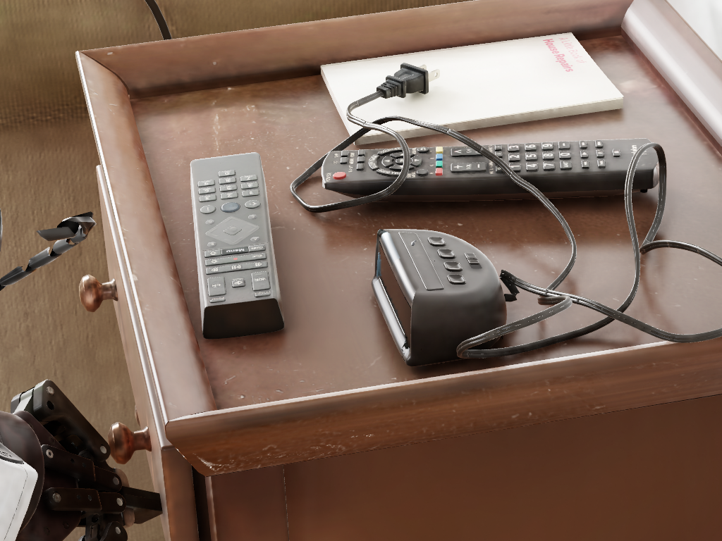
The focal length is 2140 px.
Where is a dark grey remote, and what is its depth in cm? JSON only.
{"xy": [236, 184], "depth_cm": 132.7}
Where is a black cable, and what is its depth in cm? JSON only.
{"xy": [405, 84], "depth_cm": 145.7}
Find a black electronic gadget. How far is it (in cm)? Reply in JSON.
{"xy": [436, 306], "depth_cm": 115.9}
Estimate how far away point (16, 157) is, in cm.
182.9
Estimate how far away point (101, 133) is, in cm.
139.7
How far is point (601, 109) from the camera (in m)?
1.45
